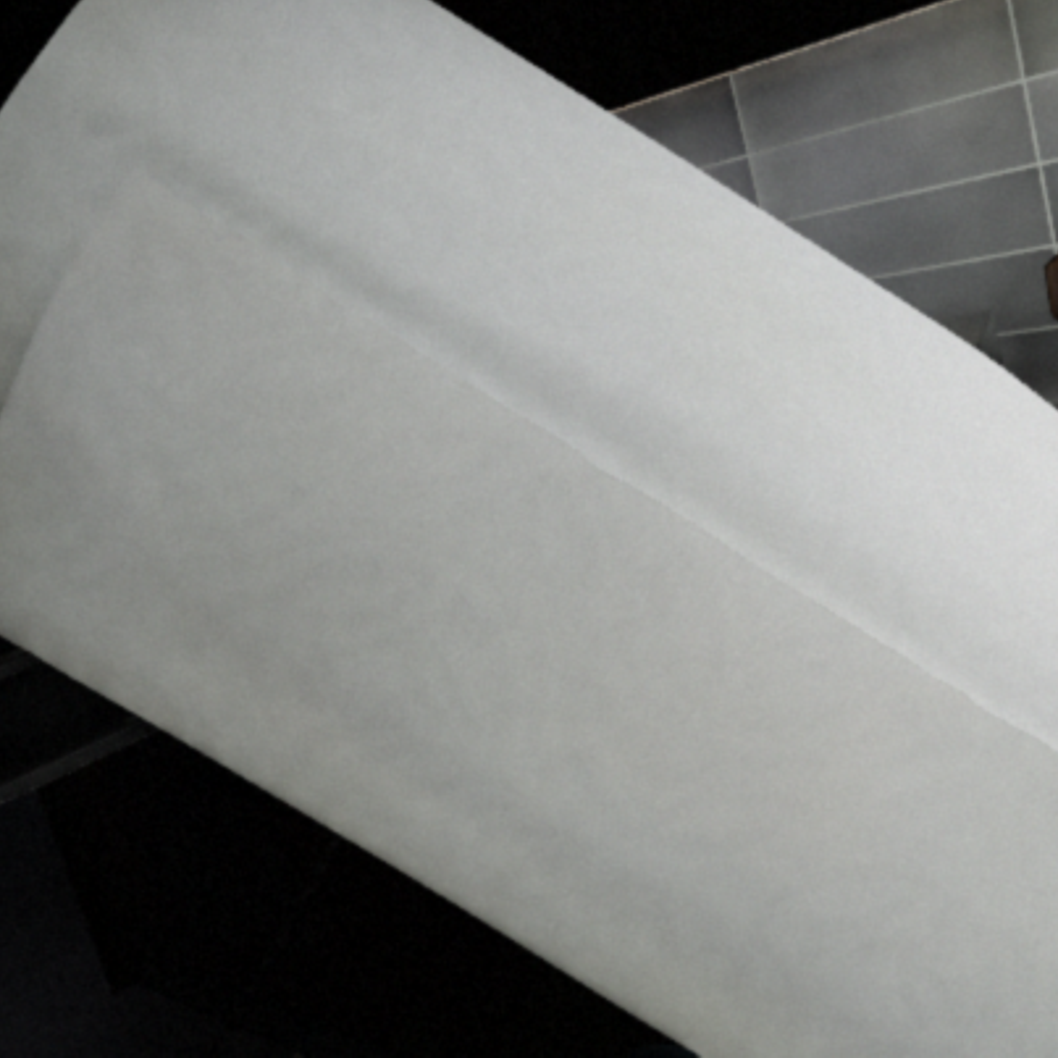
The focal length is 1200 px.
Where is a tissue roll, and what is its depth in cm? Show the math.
Position in the image: (605, 641)
Edge pixels: (493, 928), (878, 286)
Size in pixels = sqrt((878 - 493)^2 + (928 - 286)^2) = 749 px
Physical size ≈ 14.2 cm
Distance from the camera = focal length * physical size / size in pixels = 1200 * 14.2 / 749 = 22.8 cm
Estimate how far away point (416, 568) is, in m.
0.209
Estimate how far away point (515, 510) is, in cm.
20.7
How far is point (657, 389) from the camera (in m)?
0.207
